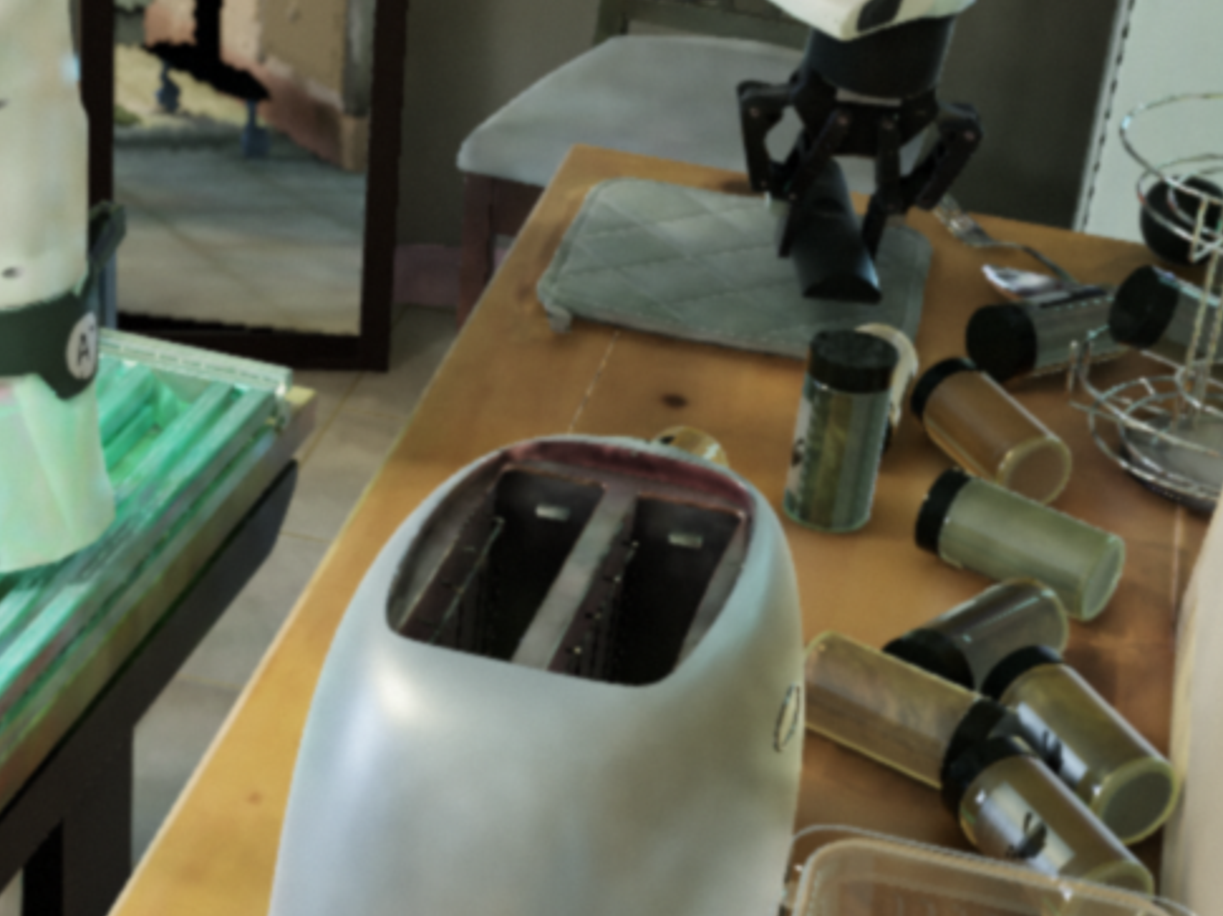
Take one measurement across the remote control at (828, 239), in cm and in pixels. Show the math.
True size ≈ 4.2 cm
Edges: (789, 251), (859, 230)
Apparent size = √((859 - 789)² + (251 - 230)²) = 73 px
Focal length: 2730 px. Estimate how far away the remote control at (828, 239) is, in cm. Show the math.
Depth = focal length × true size / apparent size = 2730 × 4.2 / 73 = 157.1 cm
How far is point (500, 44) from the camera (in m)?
3.444
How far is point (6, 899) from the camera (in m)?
1.489
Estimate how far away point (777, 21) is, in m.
3.118
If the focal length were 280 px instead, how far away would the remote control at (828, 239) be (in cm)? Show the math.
Depth = focal length × true size / apparent size = 280 × 4.2 / 73 = 16.1 cm
